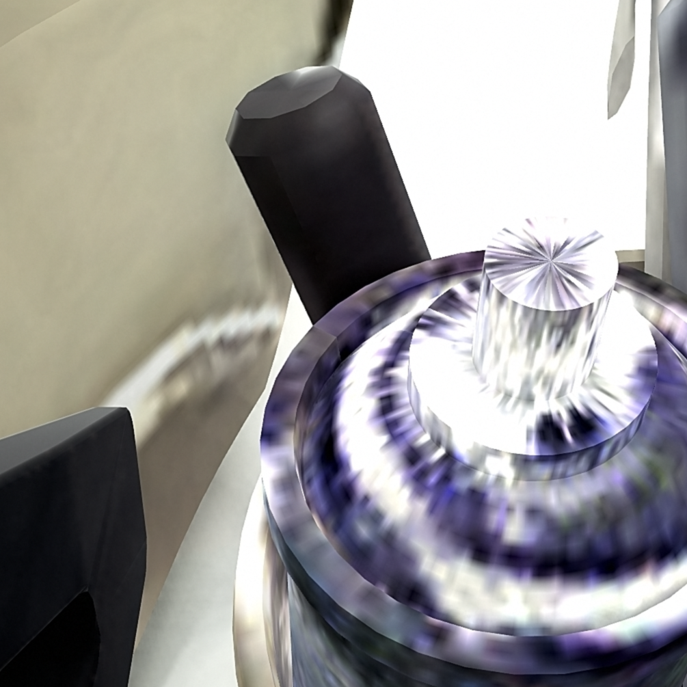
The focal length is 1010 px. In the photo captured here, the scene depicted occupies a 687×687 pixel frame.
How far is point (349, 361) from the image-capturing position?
3.25 inches

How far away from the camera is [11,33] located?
0.430 feet

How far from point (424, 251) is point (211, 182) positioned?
65 mm

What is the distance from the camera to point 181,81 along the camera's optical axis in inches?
5.76

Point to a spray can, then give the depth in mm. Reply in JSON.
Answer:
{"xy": [540, 441], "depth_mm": 66}

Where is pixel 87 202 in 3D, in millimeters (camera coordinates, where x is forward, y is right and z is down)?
(144, -36, -20)

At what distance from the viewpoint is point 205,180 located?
15.5 cm

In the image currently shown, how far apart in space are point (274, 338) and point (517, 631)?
124mm

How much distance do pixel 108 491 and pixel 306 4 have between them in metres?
0.11

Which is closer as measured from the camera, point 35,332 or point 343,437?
point 343,437

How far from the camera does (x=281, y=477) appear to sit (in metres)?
0.07

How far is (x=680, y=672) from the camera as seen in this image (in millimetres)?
77

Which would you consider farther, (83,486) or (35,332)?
(35,332)

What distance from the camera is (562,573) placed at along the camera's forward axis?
6.6 centimetres

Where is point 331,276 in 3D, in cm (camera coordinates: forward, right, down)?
(9.0, -0.1, -0.6)

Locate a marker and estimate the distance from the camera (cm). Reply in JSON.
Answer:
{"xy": [322, 163], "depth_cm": 8.4}

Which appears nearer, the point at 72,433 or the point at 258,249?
the point at 72,433

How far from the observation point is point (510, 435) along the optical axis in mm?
66

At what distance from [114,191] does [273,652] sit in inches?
3.14
